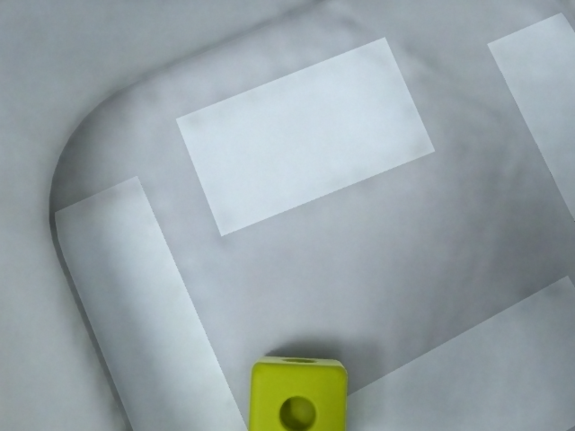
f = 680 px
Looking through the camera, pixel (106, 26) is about 9.1 in away.
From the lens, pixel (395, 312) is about 10.4 in away.
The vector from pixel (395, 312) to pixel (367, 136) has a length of 2.8 in.
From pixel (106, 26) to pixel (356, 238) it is 4.8 in.
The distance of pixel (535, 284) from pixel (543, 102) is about 2.9 in.
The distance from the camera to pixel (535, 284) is 10.4 in.
